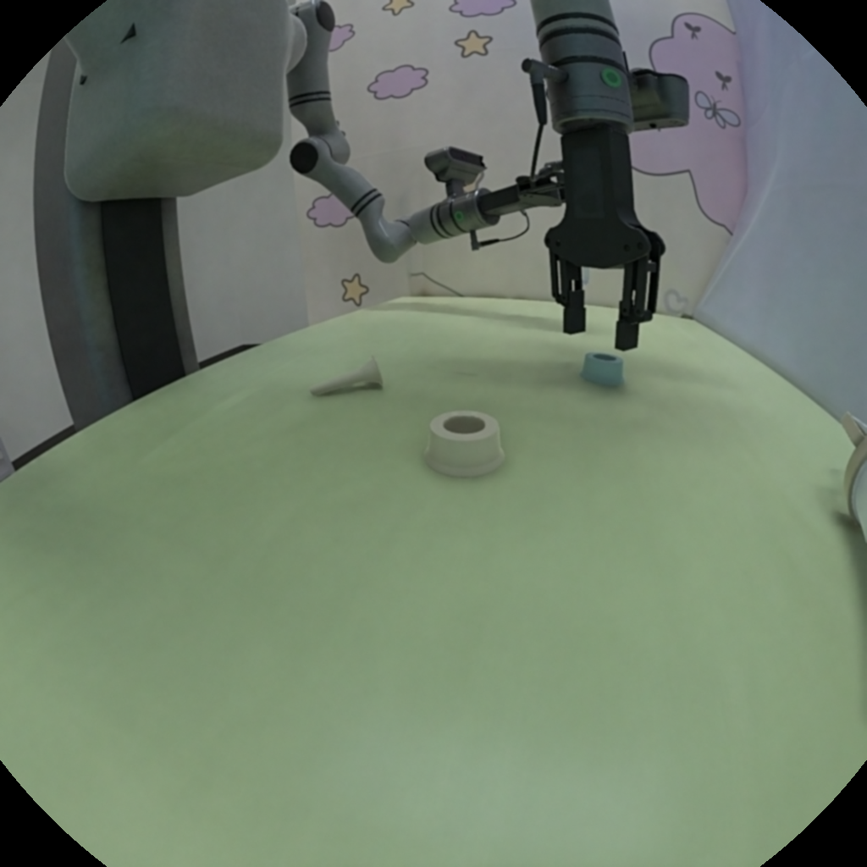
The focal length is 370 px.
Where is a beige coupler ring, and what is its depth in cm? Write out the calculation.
Position in the image: (466, 455)
Endpoints: (428, 444), (500, 444)
Apparent size = 500 - 428 = 72 px
True size ≈ 3.0 cm
Depth = focal length · true size / apparent size = 370 · 3.0 / 72 = 15.4 cm
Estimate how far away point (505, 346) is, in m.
0.340
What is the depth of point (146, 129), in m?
0.154
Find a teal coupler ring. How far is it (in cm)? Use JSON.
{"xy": [597, 369], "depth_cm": 24.4}
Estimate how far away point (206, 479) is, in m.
0.151
